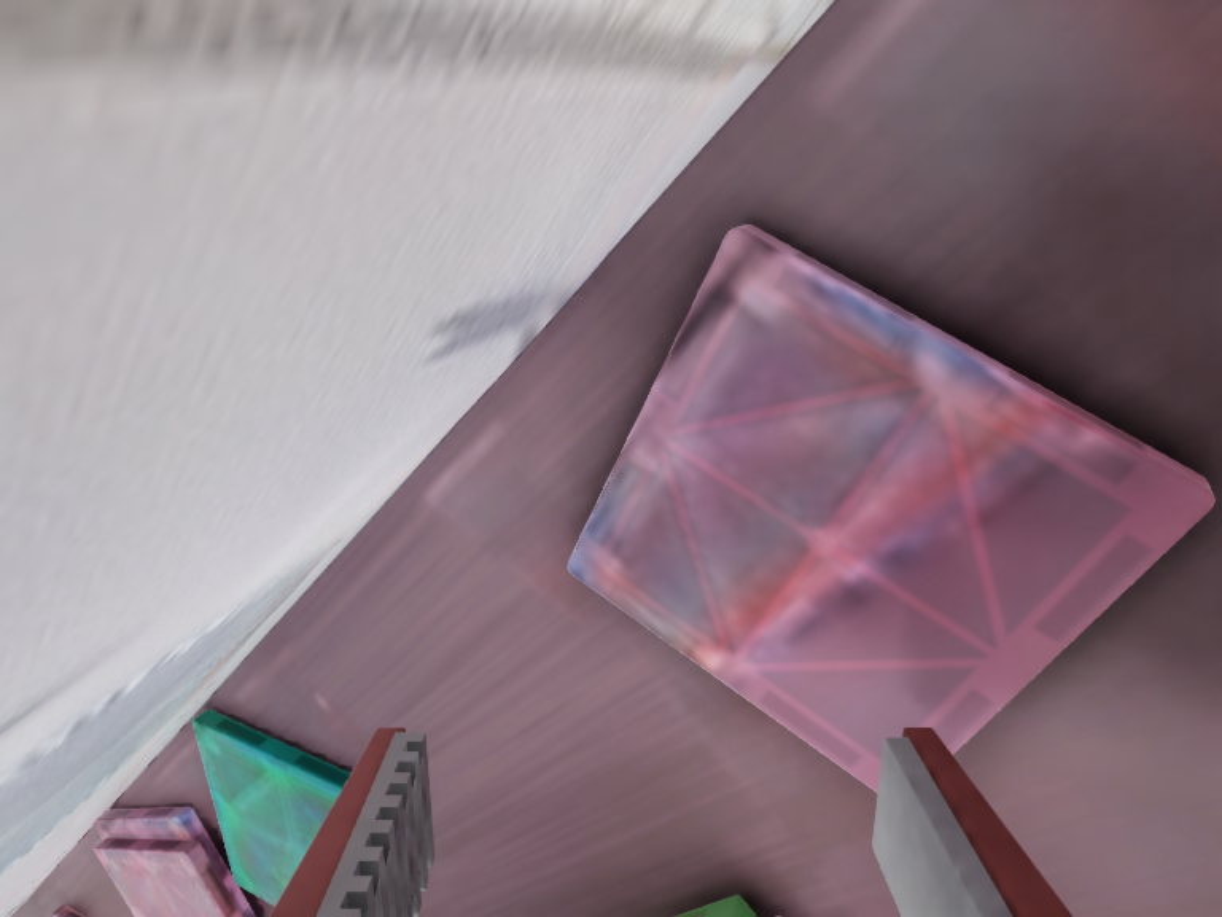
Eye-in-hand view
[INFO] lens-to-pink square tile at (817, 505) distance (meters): 0.126
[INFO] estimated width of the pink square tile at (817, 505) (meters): 0.074
